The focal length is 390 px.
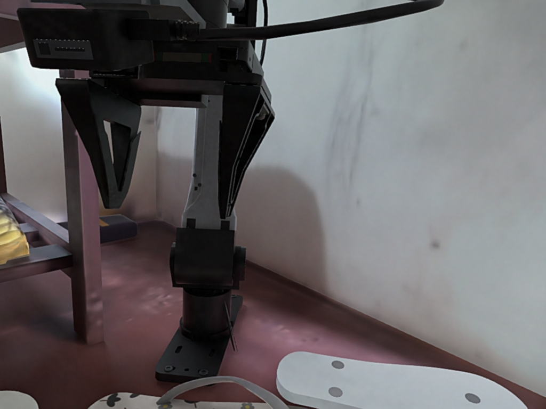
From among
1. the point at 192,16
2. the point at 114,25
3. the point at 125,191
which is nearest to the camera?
the point at 114,25

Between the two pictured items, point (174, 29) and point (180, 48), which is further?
point (180, 48)

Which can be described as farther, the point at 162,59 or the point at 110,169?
the point at 110,169

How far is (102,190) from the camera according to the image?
244 mm

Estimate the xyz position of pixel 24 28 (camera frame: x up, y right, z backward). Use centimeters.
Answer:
(7.1, -10.0, -15.5)

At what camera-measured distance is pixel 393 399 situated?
1.220ft

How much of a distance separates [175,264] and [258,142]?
225 millimetres

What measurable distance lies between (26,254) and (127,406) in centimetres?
21.0

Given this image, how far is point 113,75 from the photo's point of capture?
23.6cm

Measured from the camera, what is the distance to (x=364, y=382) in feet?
1.292

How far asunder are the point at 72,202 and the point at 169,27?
1.188 ft

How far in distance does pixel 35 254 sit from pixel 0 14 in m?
0.265

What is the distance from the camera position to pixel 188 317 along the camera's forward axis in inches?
18.87

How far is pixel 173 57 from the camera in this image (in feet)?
0.694

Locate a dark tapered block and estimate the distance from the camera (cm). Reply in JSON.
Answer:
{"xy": [115, 228], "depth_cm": 84.0}

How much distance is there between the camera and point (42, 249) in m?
0.487

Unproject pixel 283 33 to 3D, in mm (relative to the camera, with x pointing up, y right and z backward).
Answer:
(71, 4, -160)

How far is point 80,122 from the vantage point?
22.8 cm
